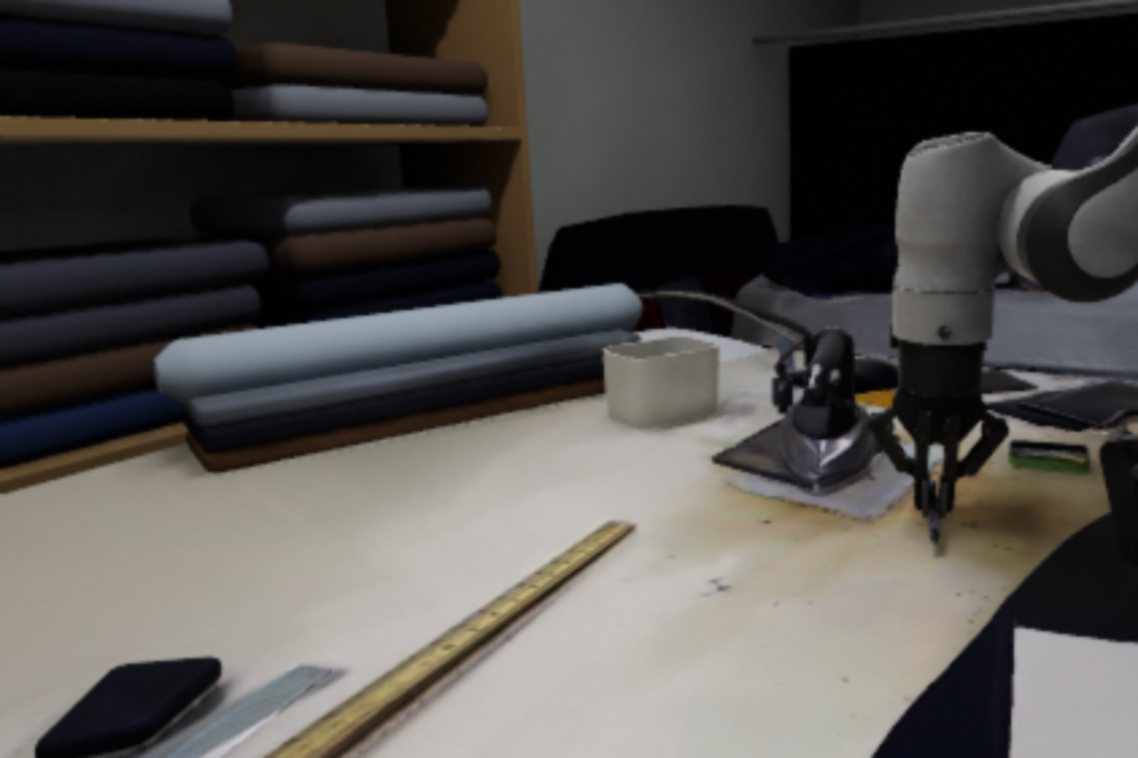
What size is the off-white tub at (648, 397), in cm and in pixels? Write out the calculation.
Real span ≈ 15.6 cm
Edge pixels: (607, 387), (719, 377)
Apparent span = sqrt((719 - 607)^2 + (387 - 377)^2) = 112 px
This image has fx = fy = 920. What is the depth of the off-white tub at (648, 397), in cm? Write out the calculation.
Distance from the camera = focal length * real span / apparent span = 920 * 15.6 / 112 = 128.1 cm
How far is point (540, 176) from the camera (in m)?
2.38
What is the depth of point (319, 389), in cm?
114.6
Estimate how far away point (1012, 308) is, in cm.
200.7
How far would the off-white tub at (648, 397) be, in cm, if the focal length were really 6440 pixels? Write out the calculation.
Distance from the camera = focal length * real span / apparent span = 6440 * 15.6 / 112 = 897.0 cm
